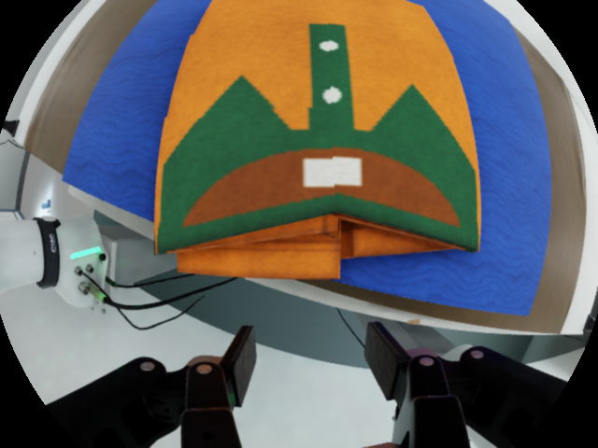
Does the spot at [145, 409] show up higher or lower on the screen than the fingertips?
lower

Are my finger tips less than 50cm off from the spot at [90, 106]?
yes

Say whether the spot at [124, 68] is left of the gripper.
yes

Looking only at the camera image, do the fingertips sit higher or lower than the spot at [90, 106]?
lower

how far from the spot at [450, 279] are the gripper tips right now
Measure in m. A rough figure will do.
0.09m

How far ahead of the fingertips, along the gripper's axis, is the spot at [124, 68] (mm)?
8mm

